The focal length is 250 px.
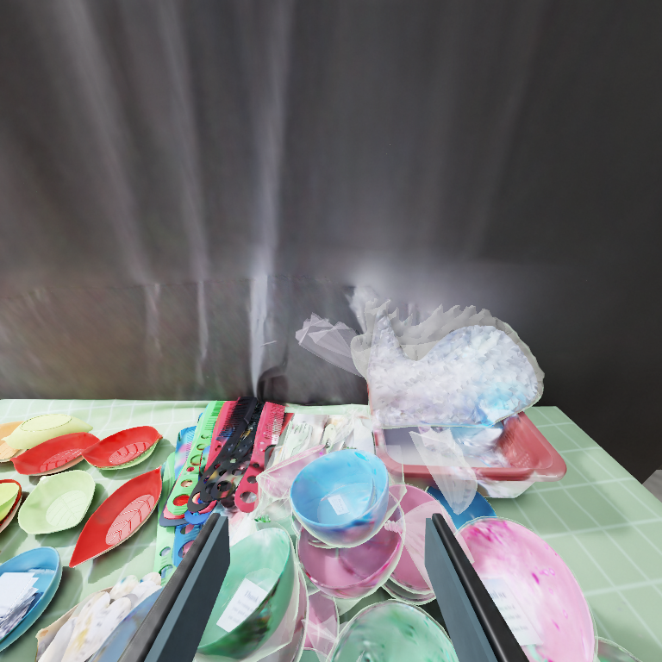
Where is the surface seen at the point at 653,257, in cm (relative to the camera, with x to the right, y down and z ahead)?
(48.8, -11.2, 37.4)

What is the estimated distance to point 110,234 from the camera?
0.359 metres

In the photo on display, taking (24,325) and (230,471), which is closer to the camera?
(230,471)

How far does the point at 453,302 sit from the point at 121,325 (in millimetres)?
563

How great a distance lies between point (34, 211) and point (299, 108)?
391 millimetres

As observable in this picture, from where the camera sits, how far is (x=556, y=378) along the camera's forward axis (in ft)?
1.588

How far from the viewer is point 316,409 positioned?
486 millimetres

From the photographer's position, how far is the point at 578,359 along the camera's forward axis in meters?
0.462

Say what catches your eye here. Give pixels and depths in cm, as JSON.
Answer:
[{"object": "blue packed bowl", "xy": [341, 515], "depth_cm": 17.0}, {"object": "light green leaf bowl", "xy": [56, 507], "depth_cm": 34.6}, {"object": "yellow-green leaf bowl", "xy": [44, 432], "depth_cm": 41.9}, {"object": "red leaf bowl", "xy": [125, 504], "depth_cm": 34.5}]

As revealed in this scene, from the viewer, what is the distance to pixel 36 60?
0.902ft

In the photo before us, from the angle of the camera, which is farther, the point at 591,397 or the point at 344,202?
the point at 591,397

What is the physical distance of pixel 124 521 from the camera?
32.9cm

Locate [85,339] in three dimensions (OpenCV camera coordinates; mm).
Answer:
(-441, 15, 444)

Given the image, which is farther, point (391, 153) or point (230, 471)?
point (230, 471)

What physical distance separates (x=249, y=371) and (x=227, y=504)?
0.691ft

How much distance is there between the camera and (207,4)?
24.6cm

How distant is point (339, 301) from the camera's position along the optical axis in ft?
1.308

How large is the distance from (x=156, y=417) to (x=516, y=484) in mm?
601
